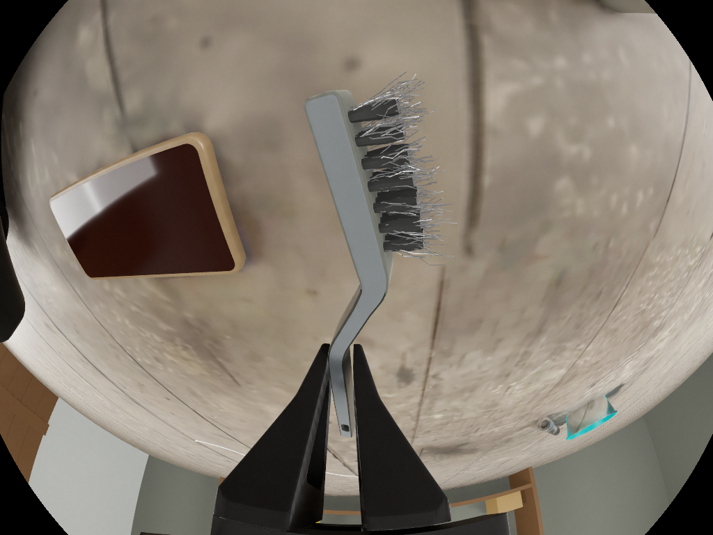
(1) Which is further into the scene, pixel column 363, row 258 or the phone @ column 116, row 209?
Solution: the phone @ column 116, row 209
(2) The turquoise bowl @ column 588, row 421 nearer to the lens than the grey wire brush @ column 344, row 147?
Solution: no
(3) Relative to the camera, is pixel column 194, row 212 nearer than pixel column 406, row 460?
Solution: no
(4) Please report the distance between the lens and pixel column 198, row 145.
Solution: about 0.092m
